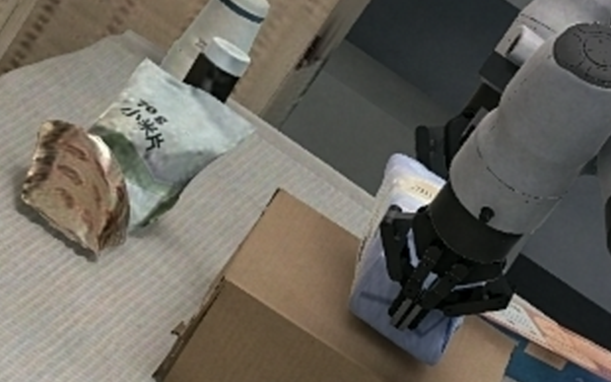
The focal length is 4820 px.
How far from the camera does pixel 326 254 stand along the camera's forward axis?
13.563 feet

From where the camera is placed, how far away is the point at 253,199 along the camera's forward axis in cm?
457.3

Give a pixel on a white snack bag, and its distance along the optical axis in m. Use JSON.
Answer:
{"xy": [172, 123], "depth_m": 4.244}

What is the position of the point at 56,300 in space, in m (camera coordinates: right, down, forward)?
(-0.205, 0.090, 3.957)

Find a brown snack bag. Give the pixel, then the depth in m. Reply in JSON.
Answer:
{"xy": [83, 162], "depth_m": 4.166}

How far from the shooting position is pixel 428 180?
4107mm

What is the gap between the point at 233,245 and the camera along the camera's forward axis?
440.0 cm

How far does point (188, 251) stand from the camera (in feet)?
14.106

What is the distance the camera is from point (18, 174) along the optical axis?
13.797ft

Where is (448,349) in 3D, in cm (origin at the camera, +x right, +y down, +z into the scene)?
(12.1, 13.5, 409.7)

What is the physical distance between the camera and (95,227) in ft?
13.547

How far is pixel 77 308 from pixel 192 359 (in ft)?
0.395

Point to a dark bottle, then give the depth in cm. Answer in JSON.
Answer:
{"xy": [215, 75], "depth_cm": 426.7}

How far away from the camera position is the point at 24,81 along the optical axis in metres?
4.473
